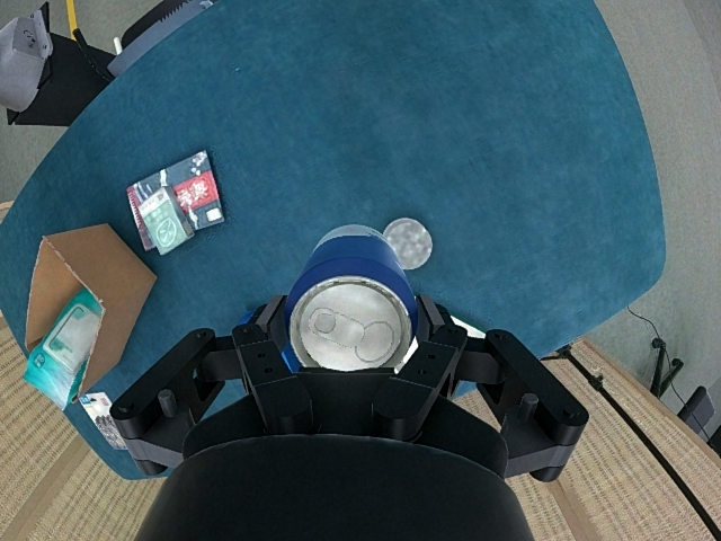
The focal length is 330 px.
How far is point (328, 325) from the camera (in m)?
0.142
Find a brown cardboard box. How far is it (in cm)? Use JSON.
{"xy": [122, 272], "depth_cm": 36.1}
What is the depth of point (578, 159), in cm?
37.6
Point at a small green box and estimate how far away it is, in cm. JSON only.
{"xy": [158, 213], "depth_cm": 36.7}
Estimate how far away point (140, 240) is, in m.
0.410
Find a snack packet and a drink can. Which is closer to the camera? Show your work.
Snack packet: pixel (190, 183), depth ≈ 37.5 cm
Drink can: pixel (343, 320), depth ≈ 14.0 cm
Comparison: 14.0 < 37.5
Closer to the camera: drink can
